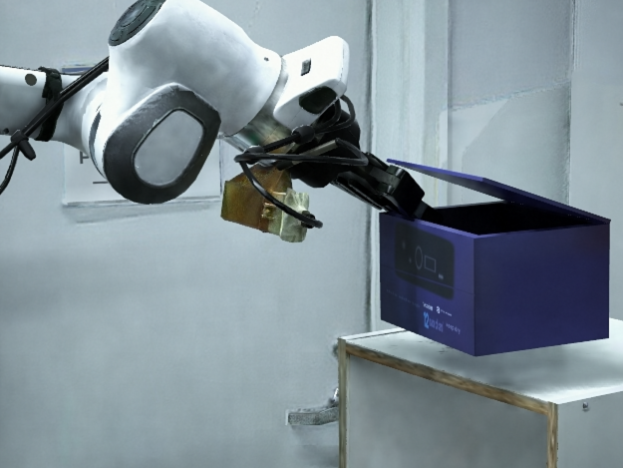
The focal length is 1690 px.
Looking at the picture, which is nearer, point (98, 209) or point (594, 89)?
point (98, 209)

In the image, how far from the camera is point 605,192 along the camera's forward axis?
2.93 metres

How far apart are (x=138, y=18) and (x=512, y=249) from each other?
1.227 feet

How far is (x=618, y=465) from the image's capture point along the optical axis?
4.801 ft

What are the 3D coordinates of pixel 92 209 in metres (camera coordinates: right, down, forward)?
(-0.343, -0.039, 2.640)

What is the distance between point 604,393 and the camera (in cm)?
144.5

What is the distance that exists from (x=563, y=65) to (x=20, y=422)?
1.13m

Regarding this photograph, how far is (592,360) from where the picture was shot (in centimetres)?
157.3

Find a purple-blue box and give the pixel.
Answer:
[535,252]

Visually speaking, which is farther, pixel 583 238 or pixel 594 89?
pixel 594 89

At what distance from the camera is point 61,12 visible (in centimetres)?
256.7

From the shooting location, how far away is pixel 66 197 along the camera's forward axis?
8.554 feet

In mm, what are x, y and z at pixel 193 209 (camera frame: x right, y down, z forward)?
(-191, -40, 2740)

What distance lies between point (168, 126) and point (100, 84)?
0.13 m

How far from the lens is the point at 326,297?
2909mm

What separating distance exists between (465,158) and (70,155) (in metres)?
0.69

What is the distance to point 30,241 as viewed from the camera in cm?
258.9

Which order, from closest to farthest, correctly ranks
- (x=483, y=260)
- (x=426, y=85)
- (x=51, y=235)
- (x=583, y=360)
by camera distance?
(x=483, y=260)
(x=583, y=360)
(x=51, y=235)
(x=426, y=85)
